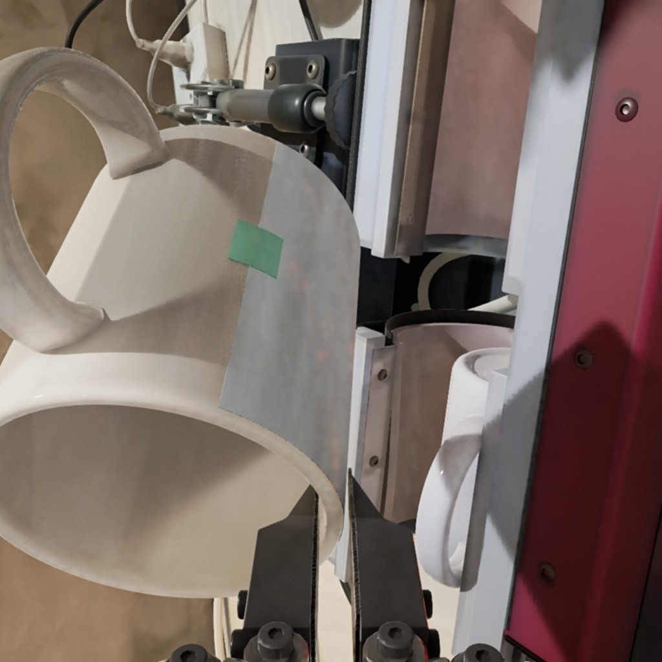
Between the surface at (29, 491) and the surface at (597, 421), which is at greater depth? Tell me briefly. The surface at (597, 421) is deeper.
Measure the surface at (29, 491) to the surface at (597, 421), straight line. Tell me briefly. The distance is about 17.6 cm.
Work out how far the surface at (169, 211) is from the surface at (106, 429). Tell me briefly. roughly 7.4 cm
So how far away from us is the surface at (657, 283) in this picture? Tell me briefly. Somewhere near 22.6 cm.
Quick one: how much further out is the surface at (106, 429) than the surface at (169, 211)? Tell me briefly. Depth difference is 4.1 cm.
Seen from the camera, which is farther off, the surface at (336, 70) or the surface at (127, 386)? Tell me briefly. Looks like the surface at (336, 70).
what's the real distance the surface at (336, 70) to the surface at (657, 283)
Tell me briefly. That's roughly 23.0 cm.
